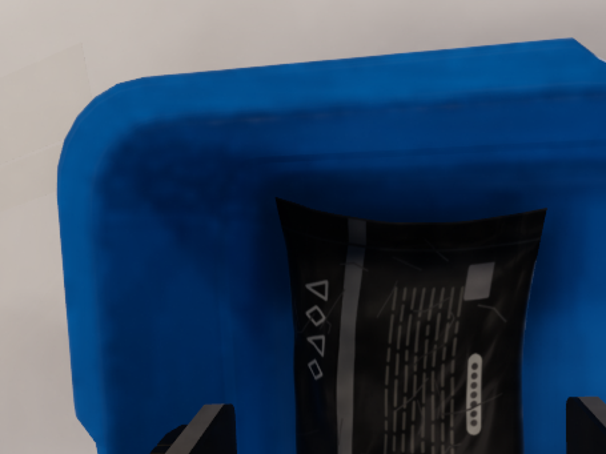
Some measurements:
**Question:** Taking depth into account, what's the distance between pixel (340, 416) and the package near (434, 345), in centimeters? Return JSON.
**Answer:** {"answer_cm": 3.7}

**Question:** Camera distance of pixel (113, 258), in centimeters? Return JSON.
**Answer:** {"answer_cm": 14.3}

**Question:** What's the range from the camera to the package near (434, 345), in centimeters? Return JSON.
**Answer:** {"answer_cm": 15.2}

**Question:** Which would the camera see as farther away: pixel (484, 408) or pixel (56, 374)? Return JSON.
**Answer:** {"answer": "pixel (56, 374)"}

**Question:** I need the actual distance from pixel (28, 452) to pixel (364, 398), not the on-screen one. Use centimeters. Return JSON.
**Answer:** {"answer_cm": 16.5}

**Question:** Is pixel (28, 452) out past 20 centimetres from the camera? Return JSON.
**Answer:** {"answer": true}

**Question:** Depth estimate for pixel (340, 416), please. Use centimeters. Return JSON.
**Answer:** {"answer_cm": 16.5}

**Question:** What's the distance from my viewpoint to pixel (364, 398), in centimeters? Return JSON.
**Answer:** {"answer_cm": 16.2}

